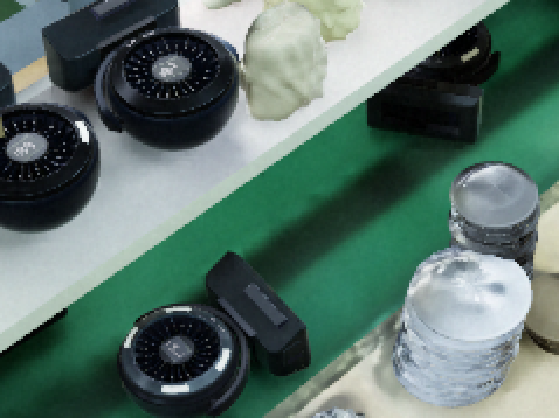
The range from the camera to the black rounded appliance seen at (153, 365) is 278 cm.
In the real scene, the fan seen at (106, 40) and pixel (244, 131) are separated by 23 cm, point to point.
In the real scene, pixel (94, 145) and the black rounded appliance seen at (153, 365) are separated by 52 cm, point to point.
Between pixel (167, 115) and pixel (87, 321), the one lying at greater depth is pixel (87, 321).
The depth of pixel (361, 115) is 318 cm.
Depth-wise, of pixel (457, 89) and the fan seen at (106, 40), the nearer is the fan seen at (106, 40).
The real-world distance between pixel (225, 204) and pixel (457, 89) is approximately 45 cm.
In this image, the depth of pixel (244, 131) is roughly 251 cm.
